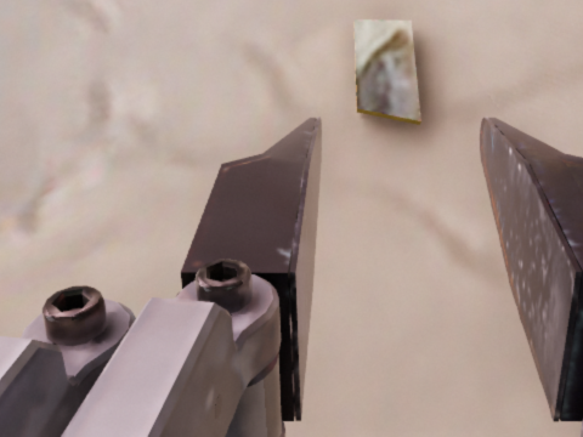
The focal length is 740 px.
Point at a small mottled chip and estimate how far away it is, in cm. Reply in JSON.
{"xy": [381, 71], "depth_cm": 16.7}
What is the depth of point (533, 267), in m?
0.094
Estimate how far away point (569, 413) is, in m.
0.084
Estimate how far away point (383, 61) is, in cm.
16.8
